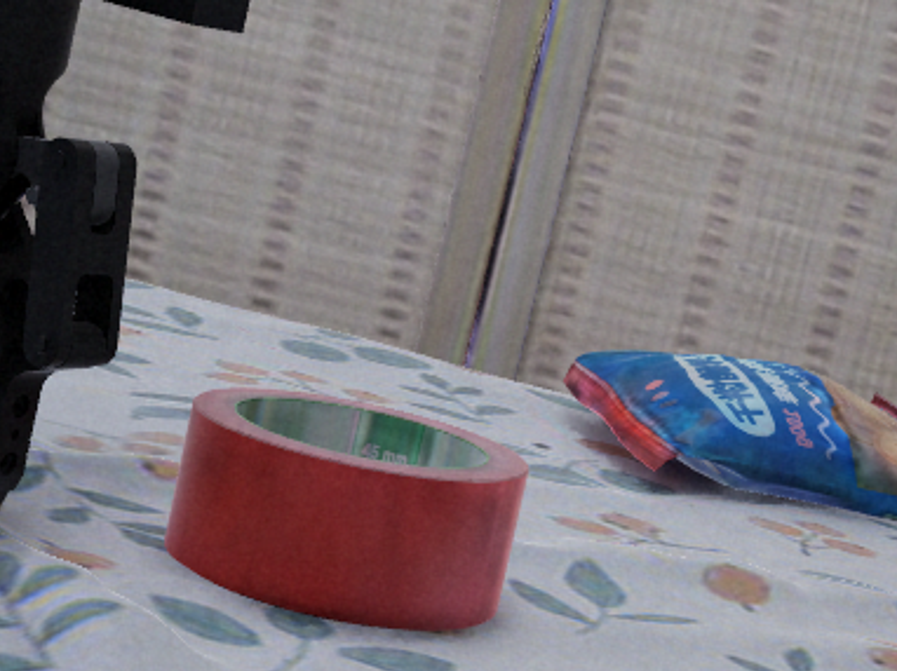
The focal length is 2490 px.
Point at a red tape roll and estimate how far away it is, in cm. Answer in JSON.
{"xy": [348, 517], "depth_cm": 68.3}
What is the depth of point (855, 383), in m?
1.273
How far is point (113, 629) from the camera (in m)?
0.597
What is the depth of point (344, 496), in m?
0.682
